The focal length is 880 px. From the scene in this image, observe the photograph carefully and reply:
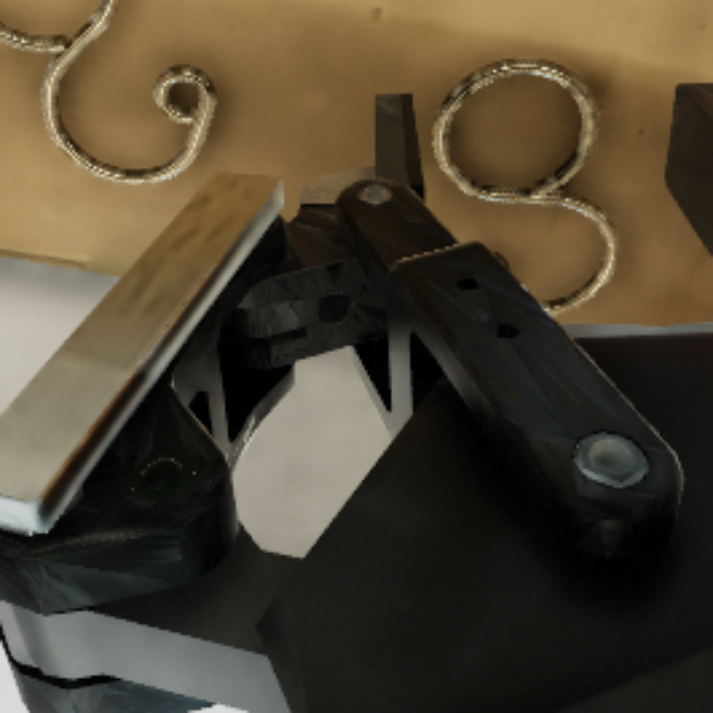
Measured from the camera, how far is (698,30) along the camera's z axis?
17.0cm

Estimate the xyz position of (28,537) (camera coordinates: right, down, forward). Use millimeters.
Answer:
(-28, 14, 79)

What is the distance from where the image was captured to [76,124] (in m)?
0.189

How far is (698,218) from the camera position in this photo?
0.500 ft

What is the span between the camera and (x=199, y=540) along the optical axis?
0.269 feet

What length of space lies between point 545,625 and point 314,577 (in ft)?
0.061

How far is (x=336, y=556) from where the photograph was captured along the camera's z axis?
0.261 ft

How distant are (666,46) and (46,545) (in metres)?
0.153

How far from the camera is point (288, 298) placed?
0.120m

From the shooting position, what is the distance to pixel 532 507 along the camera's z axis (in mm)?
81

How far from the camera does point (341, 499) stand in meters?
0.186

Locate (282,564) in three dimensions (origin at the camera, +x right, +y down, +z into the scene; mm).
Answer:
(-7, 18, 87)

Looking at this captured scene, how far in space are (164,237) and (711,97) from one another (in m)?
0.100

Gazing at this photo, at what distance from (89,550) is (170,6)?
0.127m
